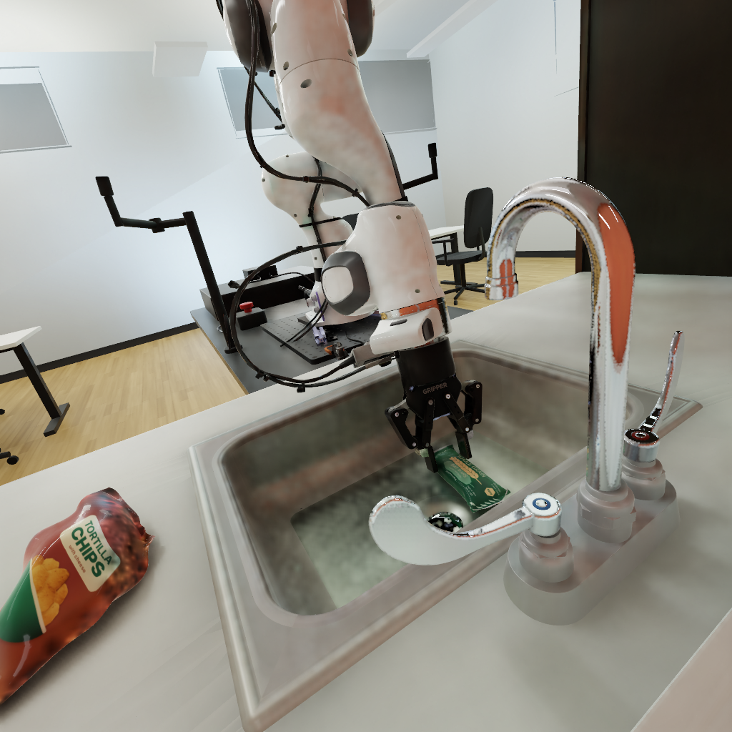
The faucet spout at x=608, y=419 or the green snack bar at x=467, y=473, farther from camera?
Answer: The green snack bar.
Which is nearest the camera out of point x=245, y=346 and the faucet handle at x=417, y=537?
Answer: The faucet handle at x=417, y=537.
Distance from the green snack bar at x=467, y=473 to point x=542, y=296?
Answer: 54.1 centimetres.
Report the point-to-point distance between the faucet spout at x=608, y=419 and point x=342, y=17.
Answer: 55.2 centimetres.
